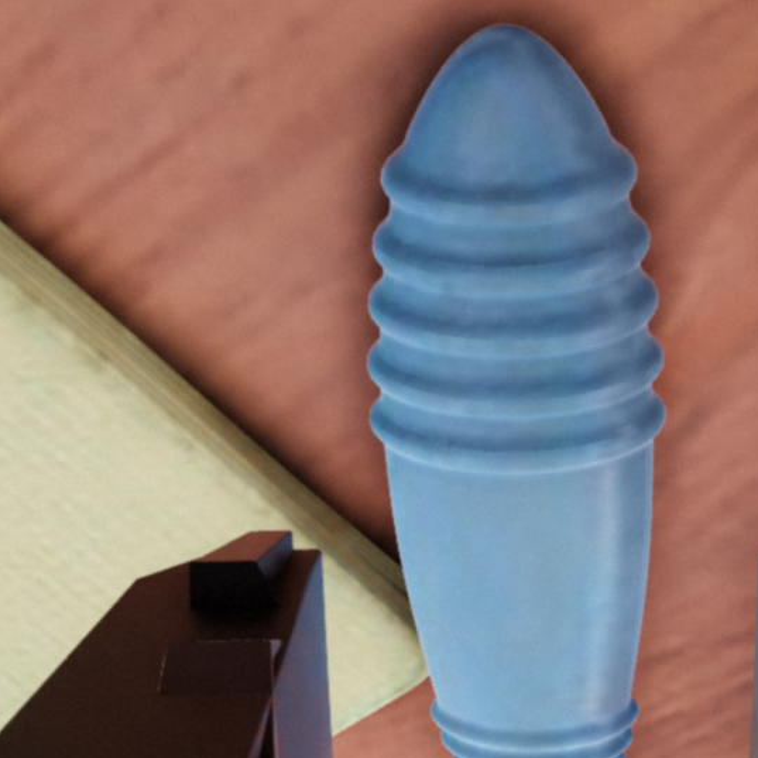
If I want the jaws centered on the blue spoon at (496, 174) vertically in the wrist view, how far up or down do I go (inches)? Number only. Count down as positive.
-1.3
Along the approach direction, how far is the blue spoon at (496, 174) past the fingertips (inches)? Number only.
0.9
